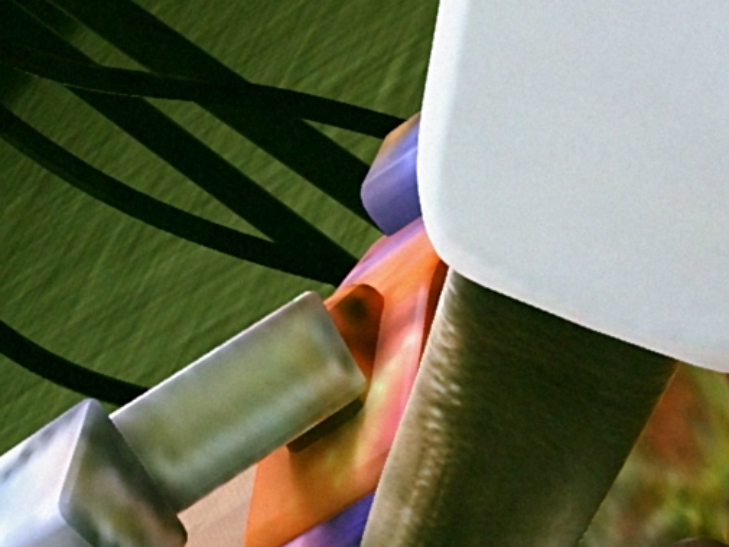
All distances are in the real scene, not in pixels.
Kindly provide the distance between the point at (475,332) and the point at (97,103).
Approximately 143.9 centimeters.

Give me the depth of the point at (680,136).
Approximately 27.0 centimeters.

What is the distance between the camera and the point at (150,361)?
Approximately 238.1 centimeters.

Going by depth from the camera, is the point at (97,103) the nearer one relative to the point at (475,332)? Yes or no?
No.

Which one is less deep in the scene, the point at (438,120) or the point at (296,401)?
The point at (438,120).

